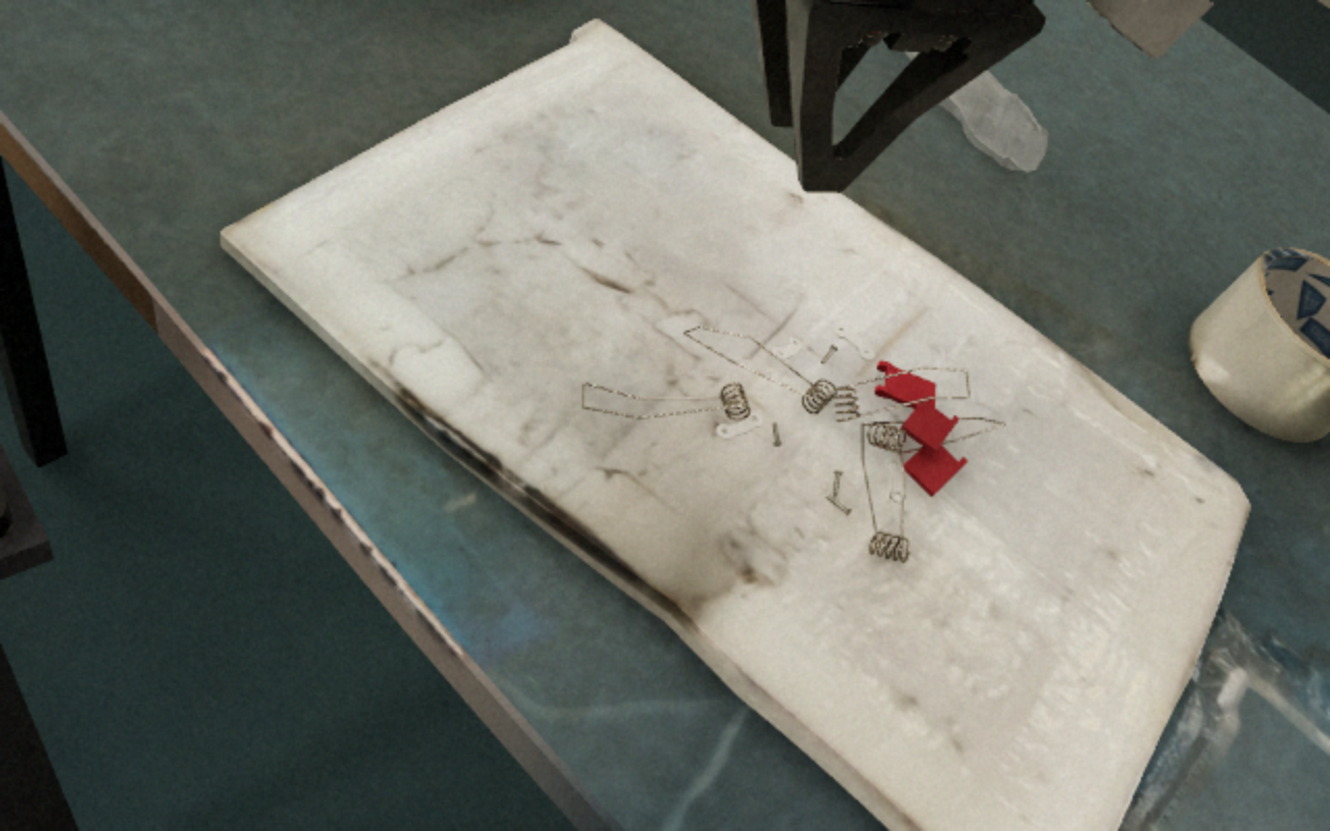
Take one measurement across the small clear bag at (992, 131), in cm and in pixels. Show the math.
Real span: about 3.4 cm
Edge pixels: (975, 147), (1024, 104)
Span in pixels = sqrt((1024 - 975)^2 + (147 - 104)^2) = 65 px
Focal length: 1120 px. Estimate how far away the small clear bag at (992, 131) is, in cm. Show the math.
Depth = focal length * real span / span in pixels = 1120 * 3.4 / 65 = 58.6 cm
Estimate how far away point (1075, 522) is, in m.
0.46
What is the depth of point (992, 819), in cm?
37.4
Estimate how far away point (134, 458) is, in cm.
118.3
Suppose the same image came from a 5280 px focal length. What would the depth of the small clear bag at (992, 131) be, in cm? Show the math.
Depth = focal length * real span / span in pixels = 5280 * 3.4 / 65 = 276.2 cm
